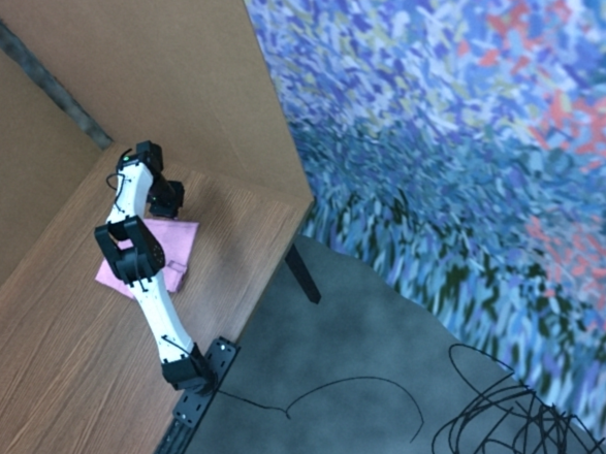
the spot at <51, 453> or the spot at <188, 153> farther away: spot at <188, 153>
depth of the spot at <2, 140> (meters): 1.22
d(the spot at <188, 153>, the spot at <266, 257>) (meters): 0.41
range to the spot at <109, 387> (meters): 1.15
the spot at <228, 282> depth estimate (meters): 1.21
the spot at <63, 337> z-depth (meters): 1.24
sensor-to-spot at <266, 257> distance (meters): 1.22
the spot at <63, 337> → the spot at <51, 453> length (meters): 0.29
